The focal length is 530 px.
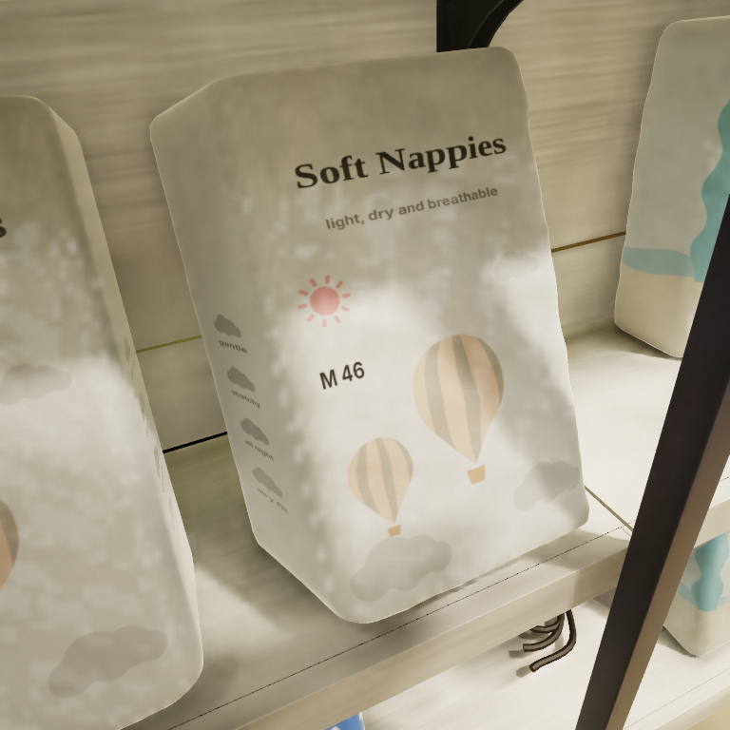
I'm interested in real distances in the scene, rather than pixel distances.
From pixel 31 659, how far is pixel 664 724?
83.6 cm

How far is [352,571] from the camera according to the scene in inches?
13.21

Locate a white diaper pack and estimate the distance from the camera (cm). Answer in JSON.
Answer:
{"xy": [426, 359], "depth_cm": 34.2}

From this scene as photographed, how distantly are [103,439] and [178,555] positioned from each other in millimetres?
98

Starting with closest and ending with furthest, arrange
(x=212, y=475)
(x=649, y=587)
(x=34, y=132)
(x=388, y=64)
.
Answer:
(x=34, y=132), (x=388, y=64), (x=649, y=587), (x=212, y=475)

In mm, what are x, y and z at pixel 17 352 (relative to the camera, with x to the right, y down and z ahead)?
(-179, -7, 271)

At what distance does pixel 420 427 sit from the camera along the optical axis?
0.342 m

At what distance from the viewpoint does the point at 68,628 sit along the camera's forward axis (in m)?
0.285

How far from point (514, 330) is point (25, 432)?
300 mm

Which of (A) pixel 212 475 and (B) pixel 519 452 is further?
(A) pixel 212 475

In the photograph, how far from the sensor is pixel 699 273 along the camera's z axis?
572 mm

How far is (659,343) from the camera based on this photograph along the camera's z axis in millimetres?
646

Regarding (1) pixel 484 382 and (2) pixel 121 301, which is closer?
(1) pixel 484 382

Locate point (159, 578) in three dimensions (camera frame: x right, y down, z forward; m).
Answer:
(-0.118, 0.123, 0.303)

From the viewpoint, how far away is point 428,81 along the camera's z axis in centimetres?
33.0

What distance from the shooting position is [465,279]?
34.7 cm

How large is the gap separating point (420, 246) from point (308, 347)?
9.7 centimetres

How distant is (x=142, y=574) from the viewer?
0.972ft
